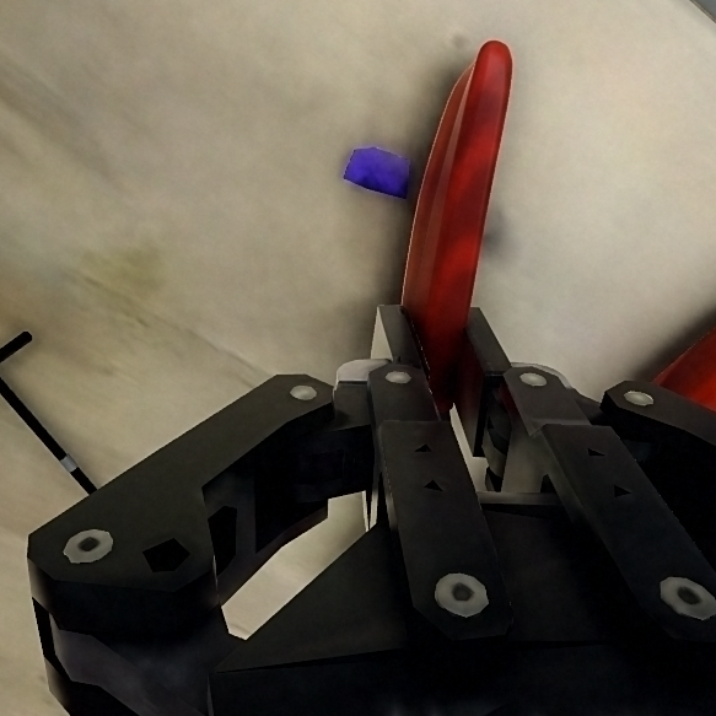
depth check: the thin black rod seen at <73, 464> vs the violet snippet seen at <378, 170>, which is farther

The thin black rod.

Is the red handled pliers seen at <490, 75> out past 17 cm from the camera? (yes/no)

No.

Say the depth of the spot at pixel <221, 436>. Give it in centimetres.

Around 10.6 cm.

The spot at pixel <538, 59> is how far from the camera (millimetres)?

Around 150 mm.

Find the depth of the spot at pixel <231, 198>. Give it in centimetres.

Around 16.1 cm.

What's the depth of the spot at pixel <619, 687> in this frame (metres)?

Around 0.073 m.

